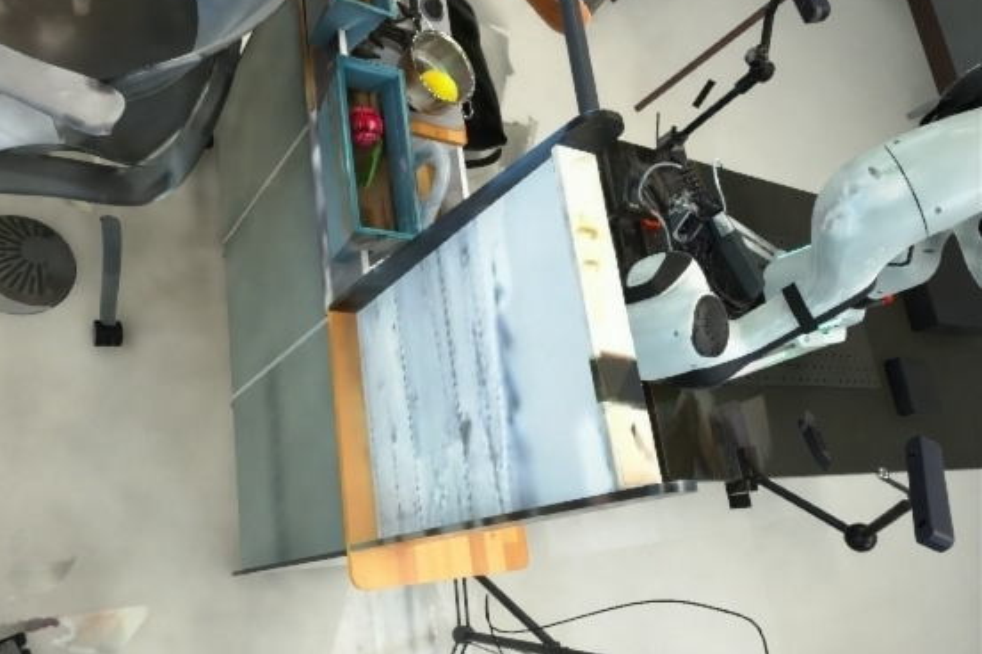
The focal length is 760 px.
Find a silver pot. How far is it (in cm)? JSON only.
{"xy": [429, 54], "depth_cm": 126.2}
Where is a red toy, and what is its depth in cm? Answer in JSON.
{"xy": [370, 123], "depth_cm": 100.6}
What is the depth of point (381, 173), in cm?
103.7
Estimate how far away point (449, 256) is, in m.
0.893
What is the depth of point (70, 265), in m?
1.484
